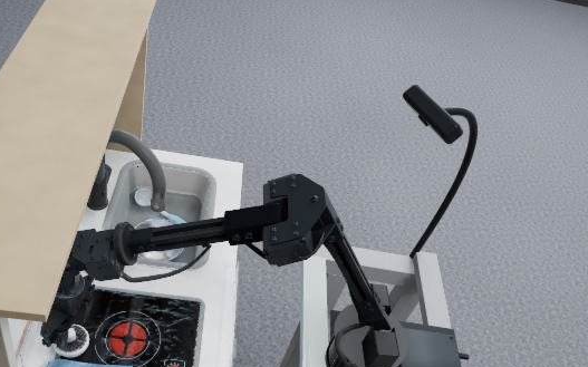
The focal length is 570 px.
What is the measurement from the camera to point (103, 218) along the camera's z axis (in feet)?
3.154

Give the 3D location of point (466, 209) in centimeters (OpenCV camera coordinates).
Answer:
(65.9, 9.7, 218.5)

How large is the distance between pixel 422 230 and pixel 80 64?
1.668 m

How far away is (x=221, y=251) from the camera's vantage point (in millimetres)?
970

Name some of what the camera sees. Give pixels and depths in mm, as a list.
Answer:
- tap spout (161, 191): 870 mm

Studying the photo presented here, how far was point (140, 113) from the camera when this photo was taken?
1019 millimetres

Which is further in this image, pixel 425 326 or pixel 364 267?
pixel 364 267

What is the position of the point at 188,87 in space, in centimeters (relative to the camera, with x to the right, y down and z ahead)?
(-44.1, -39.9, 233.0)

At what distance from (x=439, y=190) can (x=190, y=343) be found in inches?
62.25

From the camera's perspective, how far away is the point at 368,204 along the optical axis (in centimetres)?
207.9

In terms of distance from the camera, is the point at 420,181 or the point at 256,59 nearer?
the point at 420,181

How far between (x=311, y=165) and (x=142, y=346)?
55.50 inches

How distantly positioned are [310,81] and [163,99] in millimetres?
693

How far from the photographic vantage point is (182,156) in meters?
1.111

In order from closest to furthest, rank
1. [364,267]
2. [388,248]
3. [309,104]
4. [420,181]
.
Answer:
[364,267] → [388,248] → [420,181] → [309,104]

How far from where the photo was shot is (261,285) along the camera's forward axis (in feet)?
5.649

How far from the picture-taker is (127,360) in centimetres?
79.3

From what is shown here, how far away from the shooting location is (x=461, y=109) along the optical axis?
74.9cm
